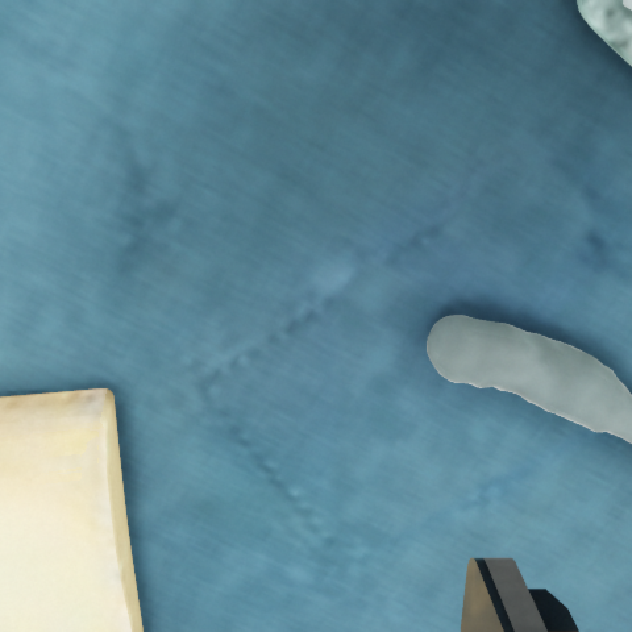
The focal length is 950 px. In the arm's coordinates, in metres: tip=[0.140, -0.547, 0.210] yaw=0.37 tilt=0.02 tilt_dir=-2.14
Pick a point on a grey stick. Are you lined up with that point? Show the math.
Grey stick: pixel (545, 375)
Going straight down, the gripper lands at: (230, 321)
Error right in the image ≈ 0.090 m
Error up in the image ≈ -0.009 m
Image right, in the arm's axes = (cos(yaw), sin(yaw)) = (cos(0.37), sin(0.37)) = (0.932, 0.362)
Image up, in the arm's axes = (-sin(yaw), cos(yaw)) = (-0.362, 0.932)
Move = error right * image right + error up * image up = 0.090 * (0.932, 0.362) + (-0.009) * (-0.362, 0.932) = (0.087, 0.024) m
New position = tip + move = (0.140, -0.547) + (0.087, 0.024) = (0.227, -0.523) m
Distance to move = sqrt(0.087^2 + 0.024^2) = 0.090 m
Lined up (within 0.02 m)? 0.090 >= 0.02, so no
